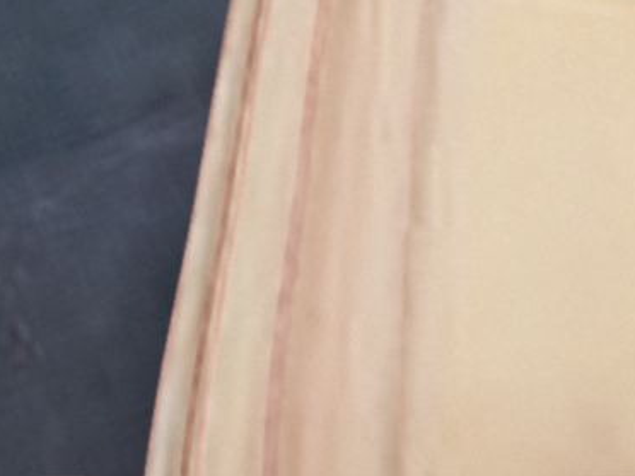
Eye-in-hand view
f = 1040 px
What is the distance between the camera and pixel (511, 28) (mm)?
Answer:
About 199 mm from the camera.
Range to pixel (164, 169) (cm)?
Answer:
Looks like 25.2 cm.
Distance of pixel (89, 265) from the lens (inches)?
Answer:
I'd estimate 9.5 in.
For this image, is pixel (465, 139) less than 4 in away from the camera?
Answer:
Nope.
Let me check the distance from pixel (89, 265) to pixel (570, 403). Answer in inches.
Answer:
I'd say 4.8 in.
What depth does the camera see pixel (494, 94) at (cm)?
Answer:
Pixel (494, 94) sits about 19.3 cm away.
